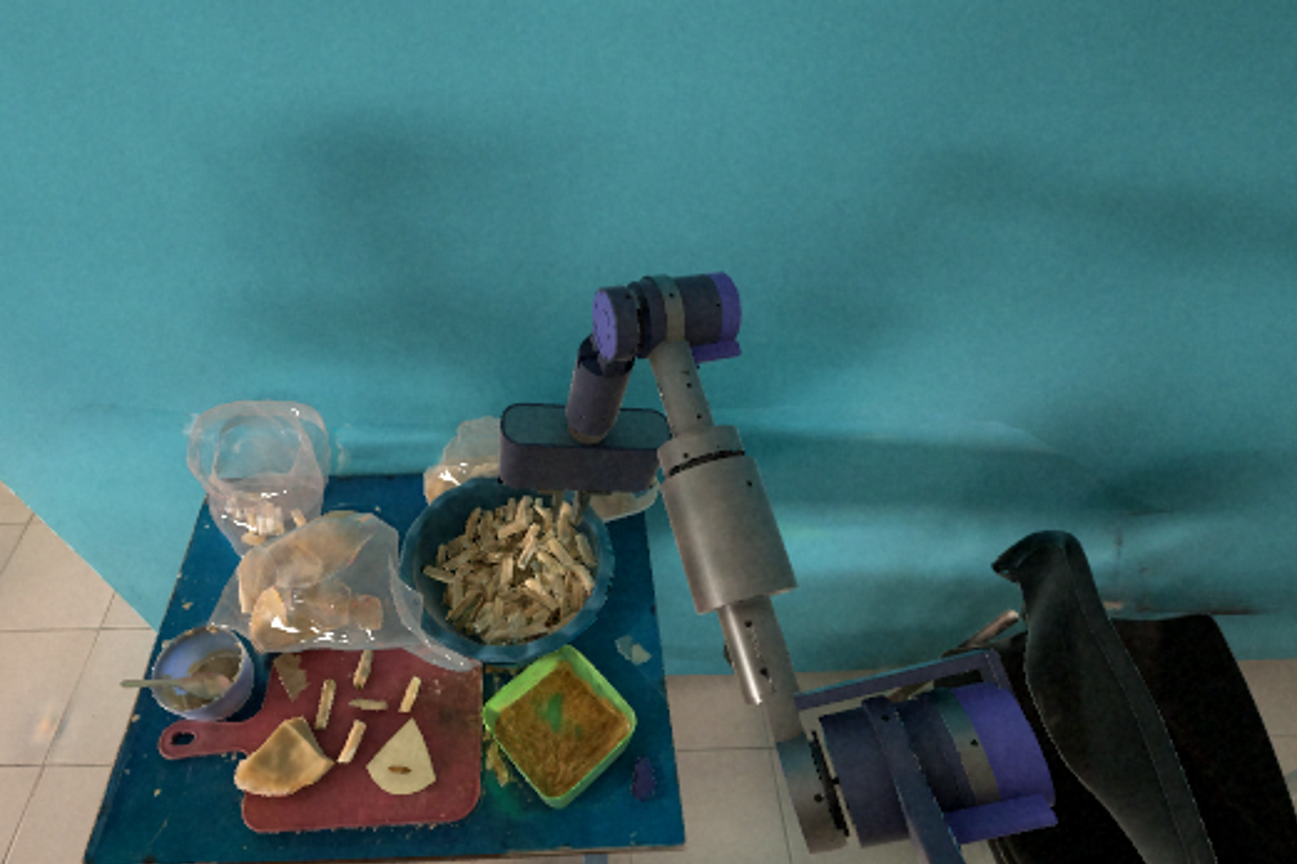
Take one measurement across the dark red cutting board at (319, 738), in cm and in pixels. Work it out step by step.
Actual size ≈ 34.9 cm
Edge pixels: (159, 748), (482, 729)
Size in pixels = √((482 − 159)² + (748 − 729)²) = 324 px
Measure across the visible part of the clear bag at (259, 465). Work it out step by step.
Actual size ≈ 14.8 cm
Edge pixels: (207, 492), (325, 433)
Size in pixels = √((325 − 207)² + (492 − 433)²) = 132 px
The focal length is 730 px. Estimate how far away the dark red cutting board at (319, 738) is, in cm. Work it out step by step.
Distance = focal length × actual size / size in pixels = 730 × 34.9 / 324 = 78.6 cm
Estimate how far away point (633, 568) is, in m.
0.922
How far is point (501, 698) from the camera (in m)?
0.773
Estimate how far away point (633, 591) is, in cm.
90.2
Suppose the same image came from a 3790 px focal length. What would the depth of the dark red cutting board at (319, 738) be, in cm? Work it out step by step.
Distance = focal length × actual size / size in pixels = 3790 × 34.9 / 324 = 408.2 cm
